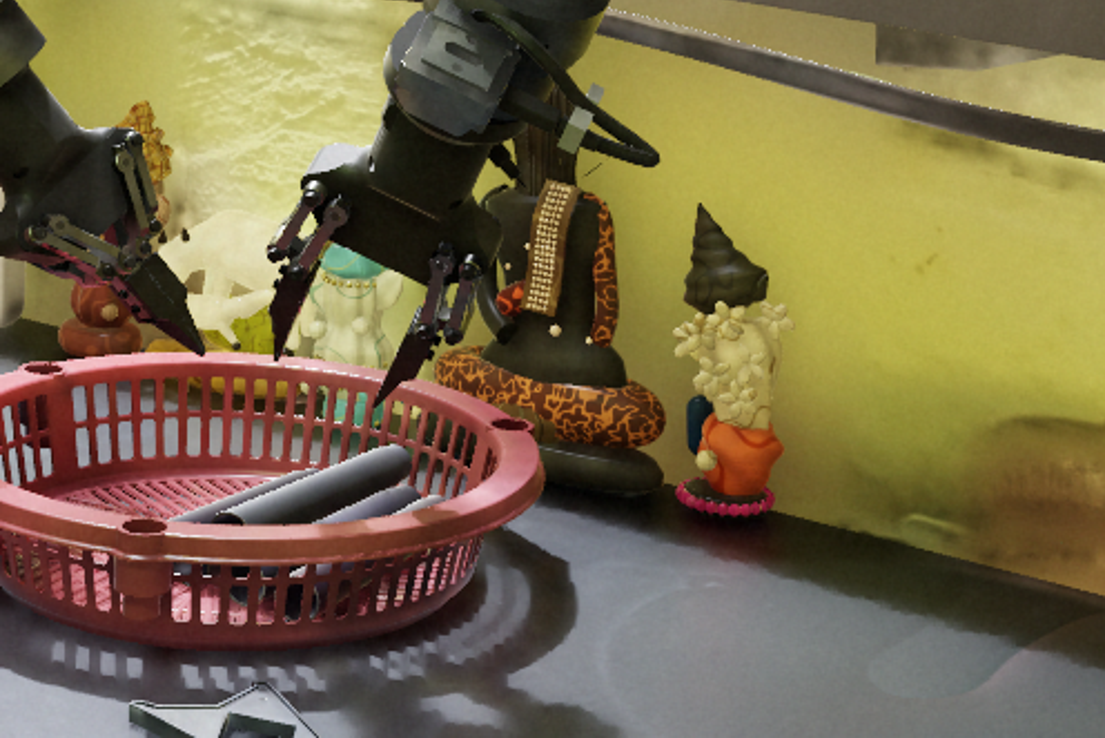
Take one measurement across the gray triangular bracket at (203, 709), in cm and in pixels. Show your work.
Actual size ≈ 7.1 cm
Edge pixels: (129, 709), (293, 709)
Apparent size = 293 - 129 = 164 px
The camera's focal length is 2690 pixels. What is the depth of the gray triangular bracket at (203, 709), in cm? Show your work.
Distance = focal length * actual size / apparent size = 2690 * 7.1 / 164 = 116.5 cm
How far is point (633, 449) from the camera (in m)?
1.56
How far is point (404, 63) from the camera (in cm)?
107.8
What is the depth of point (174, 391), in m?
1.66
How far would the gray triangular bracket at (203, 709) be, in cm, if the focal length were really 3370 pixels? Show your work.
Distance = focal length * actual size / apparent size = 3370 * 7.1 / 164 = 145.9 cm
